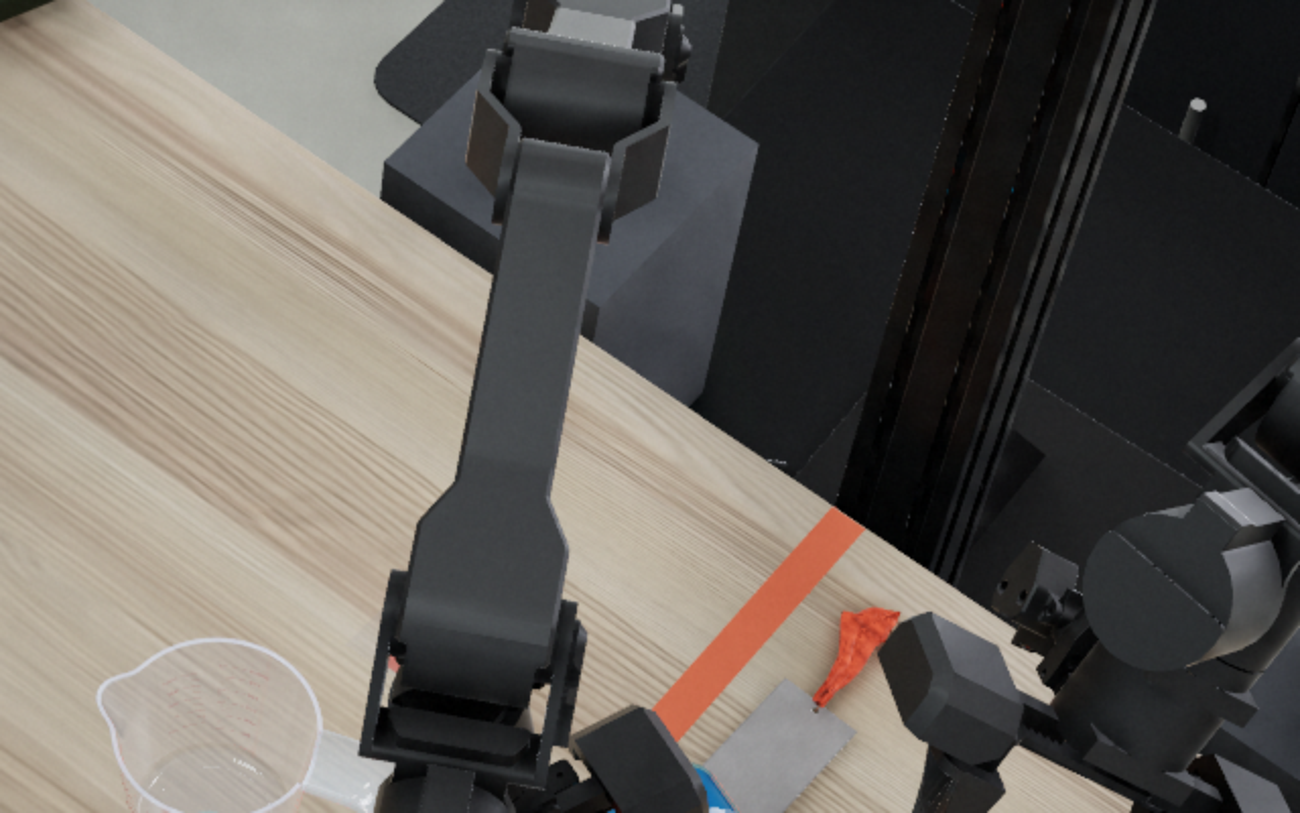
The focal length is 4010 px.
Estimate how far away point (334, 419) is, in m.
1.97
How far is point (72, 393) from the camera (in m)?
1.96
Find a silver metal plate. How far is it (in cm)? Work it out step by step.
Location: (746, 765)
Endpoints: (785, 678), (850, 739)
Span in pixels = √((850 − 785)² + (739 − 678)²) = 89 px
Physical span ≈ 4.3 cm
Depth = focal length × physical span ÷ span in pixels = 4010 × 4.3 ÷ 89 = 193.7 cm
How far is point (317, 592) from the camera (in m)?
1.92
